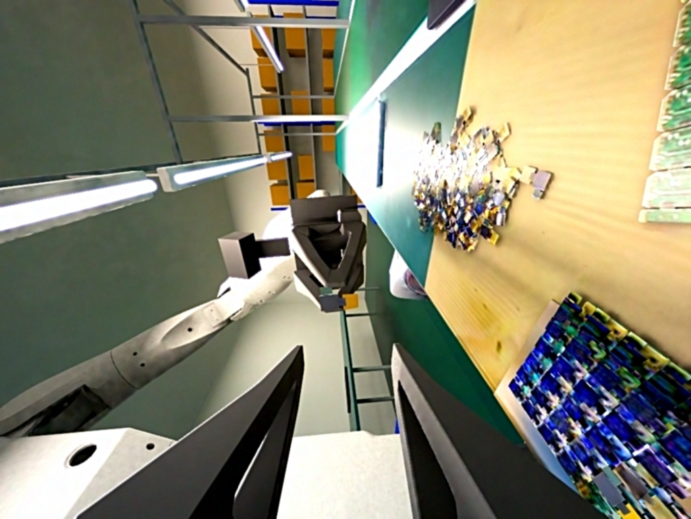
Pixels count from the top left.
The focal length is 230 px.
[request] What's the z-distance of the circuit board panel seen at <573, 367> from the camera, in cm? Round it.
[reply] approximately 16 cm
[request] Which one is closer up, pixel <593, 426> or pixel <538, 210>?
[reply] pixel <593, 426>
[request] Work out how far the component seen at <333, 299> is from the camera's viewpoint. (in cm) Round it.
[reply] approximately 16 cm
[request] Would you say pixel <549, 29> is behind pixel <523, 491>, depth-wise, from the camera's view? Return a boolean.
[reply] true
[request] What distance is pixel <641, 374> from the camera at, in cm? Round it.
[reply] approximately 12 cm
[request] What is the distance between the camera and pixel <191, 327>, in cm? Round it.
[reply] approximately 60 cm
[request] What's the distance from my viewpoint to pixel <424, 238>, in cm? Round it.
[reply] approximately 40 cm
